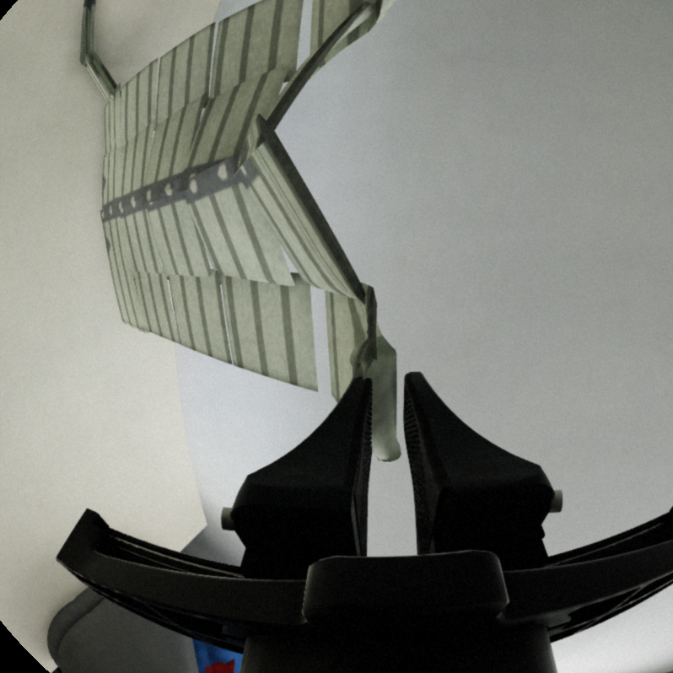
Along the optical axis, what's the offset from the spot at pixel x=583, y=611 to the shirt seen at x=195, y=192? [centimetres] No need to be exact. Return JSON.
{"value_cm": 15}

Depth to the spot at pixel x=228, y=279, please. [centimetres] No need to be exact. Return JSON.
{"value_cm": 21}

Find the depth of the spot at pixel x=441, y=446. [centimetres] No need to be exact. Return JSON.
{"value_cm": 7}

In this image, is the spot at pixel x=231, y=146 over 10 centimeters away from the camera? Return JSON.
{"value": true}

